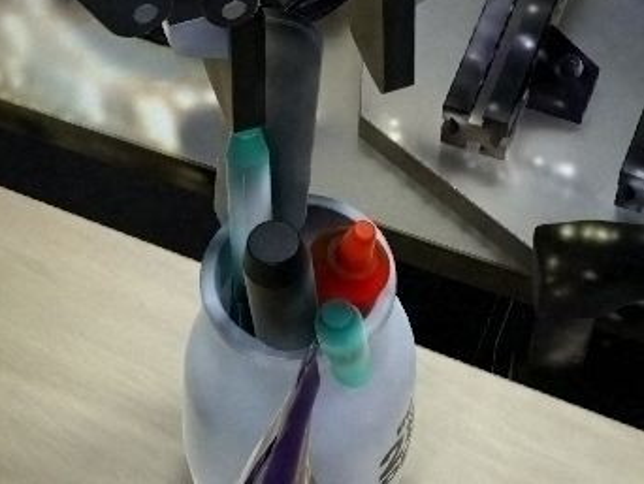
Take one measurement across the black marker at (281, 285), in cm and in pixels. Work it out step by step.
True size: about 1.7 cm
Edge pixels: (246, 291), (314, 280)
Size in pixels = sqrt((314 - 246)^2 + (291 - 280)^2) = 69 px
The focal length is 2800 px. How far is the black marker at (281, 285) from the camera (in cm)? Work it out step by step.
Depth = focal length * true size / size in pixels = 2800 * 1.7 / 69 = 69.0 cm
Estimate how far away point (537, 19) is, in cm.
92.7
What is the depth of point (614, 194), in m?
0.921
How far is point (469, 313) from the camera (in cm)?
183.8
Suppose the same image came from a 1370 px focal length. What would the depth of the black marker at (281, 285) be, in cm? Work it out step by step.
Depth = focal length * true size / size in pixels = 1370 * 1.7 / 69 = 33.8 cm
